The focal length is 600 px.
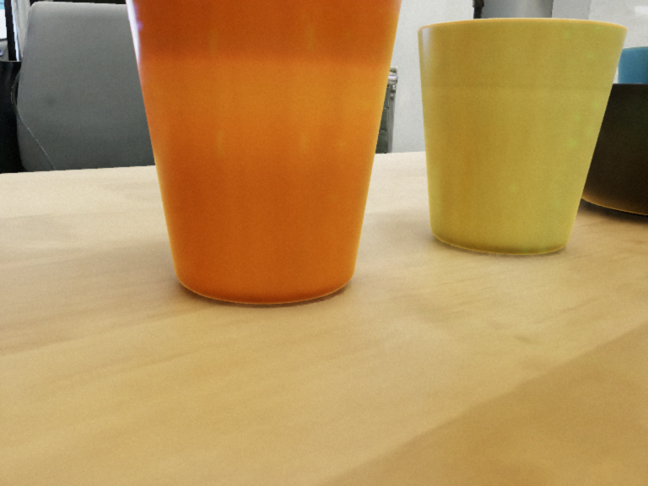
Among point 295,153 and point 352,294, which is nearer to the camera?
point 295,153

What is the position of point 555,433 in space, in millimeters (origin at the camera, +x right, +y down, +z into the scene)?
(41, 34, 107)

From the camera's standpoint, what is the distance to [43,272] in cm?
19.0

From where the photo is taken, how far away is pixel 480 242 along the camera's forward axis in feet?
0.749

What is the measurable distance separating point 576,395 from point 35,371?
11.1cm

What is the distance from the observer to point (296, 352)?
5.40 inches

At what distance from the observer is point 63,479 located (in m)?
0.090

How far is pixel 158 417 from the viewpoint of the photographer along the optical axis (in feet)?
0.355

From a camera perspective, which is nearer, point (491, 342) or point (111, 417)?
point (111, 417)

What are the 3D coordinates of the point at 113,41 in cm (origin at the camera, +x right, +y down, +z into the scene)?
(-60.8, -58.1, 173.0)

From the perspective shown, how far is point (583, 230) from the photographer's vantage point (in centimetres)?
27.8

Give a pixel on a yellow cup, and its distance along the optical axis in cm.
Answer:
[538,130], 20.9 cm

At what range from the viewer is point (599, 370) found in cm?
13.3

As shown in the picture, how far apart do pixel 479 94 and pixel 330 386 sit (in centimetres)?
13.2

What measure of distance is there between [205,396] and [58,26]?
1.897 meters

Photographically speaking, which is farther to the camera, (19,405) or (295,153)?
(295,153)

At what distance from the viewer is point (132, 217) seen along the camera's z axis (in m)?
0.275

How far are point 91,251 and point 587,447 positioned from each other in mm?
175
